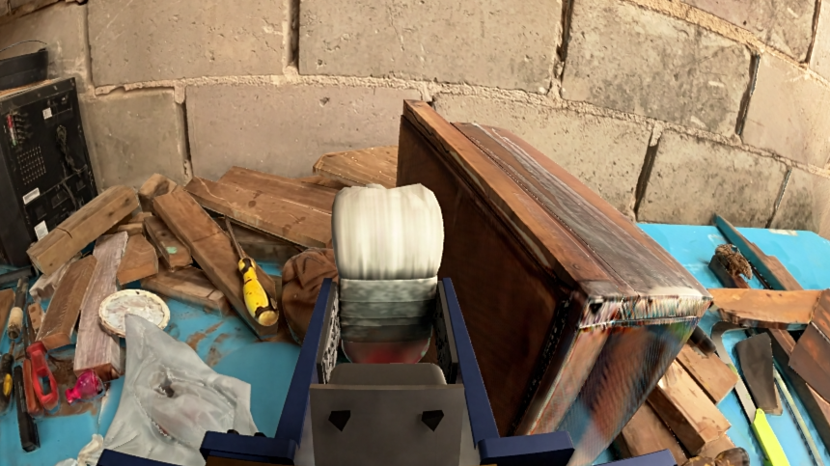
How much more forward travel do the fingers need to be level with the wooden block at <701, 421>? About 2.9 cm along the axis.
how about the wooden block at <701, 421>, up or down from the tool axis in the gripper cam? Needs to go down.
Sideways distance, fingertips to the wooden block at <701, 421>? 30.0 cm right or so.
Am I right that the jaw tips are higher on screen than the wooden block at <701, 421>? Yes.
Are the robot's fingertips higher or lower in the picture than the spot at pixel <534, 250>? In the picture, the robot's fingertips appear lower than the spot at pixel <534, 250>.
